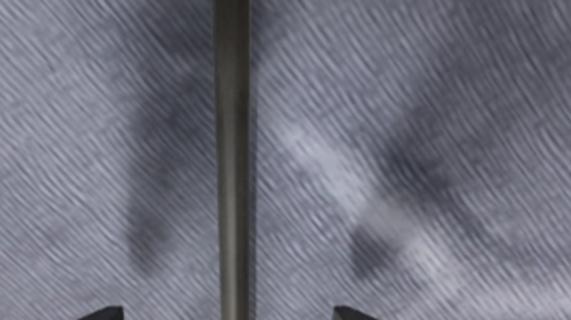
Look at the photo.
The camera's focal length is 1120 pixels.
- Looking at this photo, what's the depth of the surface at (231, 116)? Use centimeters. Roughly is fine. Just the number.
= 17
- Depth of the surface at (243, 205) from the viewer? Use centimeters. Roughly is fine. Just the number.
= 18
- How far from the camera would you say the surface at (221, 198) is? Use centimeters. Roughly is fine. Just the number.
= 18
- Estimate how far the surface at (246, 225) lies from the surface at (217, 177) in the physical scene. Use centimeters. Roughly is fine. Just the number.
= 1
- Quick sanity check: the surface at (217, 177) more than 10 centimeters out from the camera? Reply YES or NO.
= YES
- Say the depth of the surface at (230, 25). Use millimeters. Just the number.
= 161
